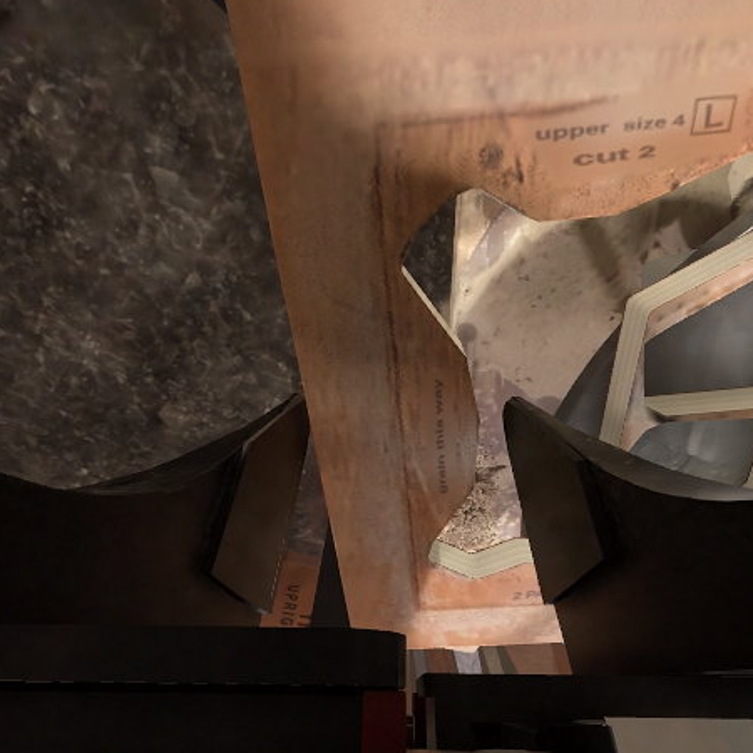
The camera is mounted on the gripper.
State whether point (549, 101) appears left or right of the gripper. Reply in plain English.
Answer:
Hmm, right.
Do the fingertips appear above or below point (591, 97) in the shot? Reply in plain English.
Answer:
The fingertips appear below point (591, 97) in the shot.
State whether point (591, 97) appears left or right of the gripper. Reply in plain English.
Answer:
Hmm, right.
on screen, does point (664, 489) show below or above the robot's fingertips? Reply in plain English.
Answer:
In the picture, point (664, 489) is below the robot's fingertips.
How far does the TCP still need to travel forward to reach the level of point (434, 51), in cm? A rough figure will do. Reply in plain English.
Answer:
3 cm along the approach axis.
